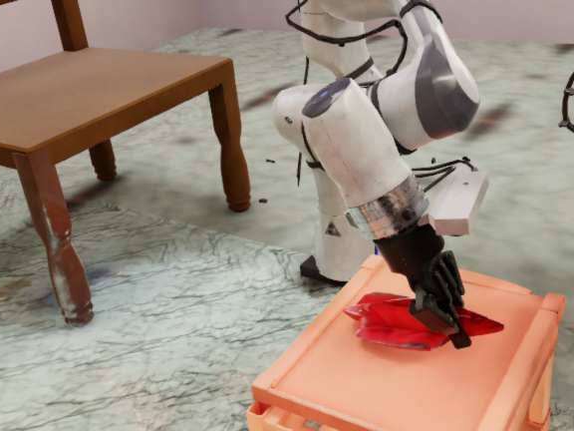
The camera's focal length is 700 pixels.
How far is the wooden chair located at [40, 130] from me, looking through this camera (millimetres)? Answer: 1308 mm.
How far is the surface at [368, 312] from me, looking through this camera (millimetres)? Answer: 916 mm.
How far is the surface at [233, 79] from me, looking through this camera (millimetres)? Answer: 1647 mm.
How far is the surface at [505, 364] from me, looking through this camera (millimetres)? Answer: 856 mm.
How far is the surface at [470, 352] from me, looking through this camera (millimetres)? Answer: 882 mm.
How far is the surface at [458, 126] from me, looking through this camera (millimetres)? Answer: 820 mm.
